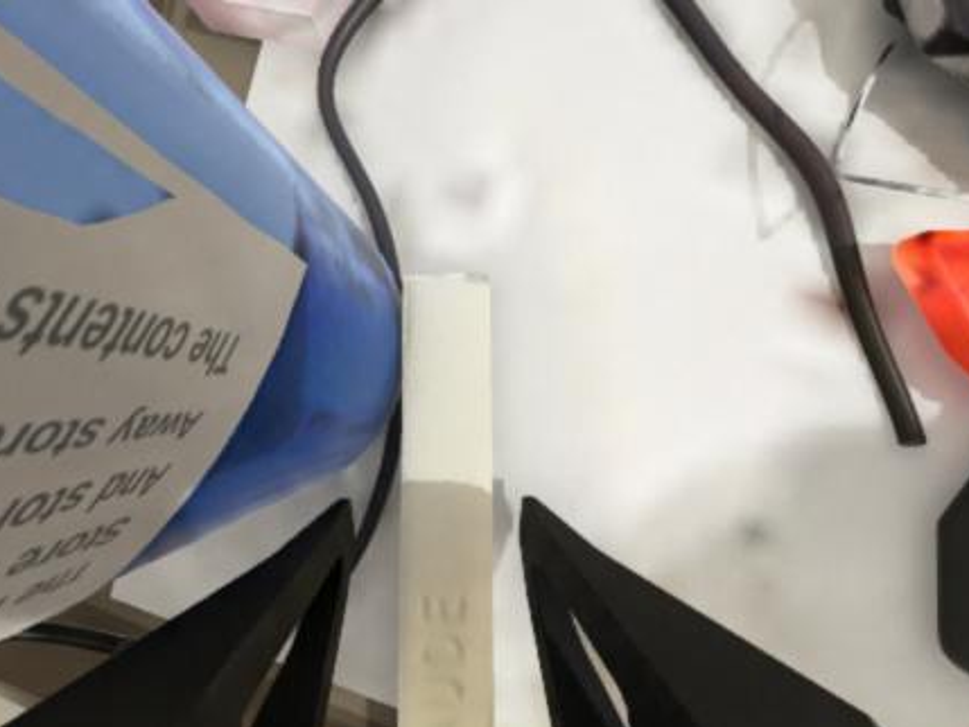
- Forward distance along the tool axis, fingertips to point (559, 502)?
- 0.007 m
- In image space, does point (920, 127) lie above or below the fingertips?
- above
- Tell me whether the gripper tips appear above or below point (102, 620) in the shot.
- above
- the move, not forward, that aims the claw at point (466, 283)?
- right by 0.009 m; up by 0.058 m
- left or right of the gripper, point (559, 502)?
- right
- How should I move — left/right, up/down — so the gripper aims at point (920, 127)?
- right by 0.127 m; up by 0.093 m
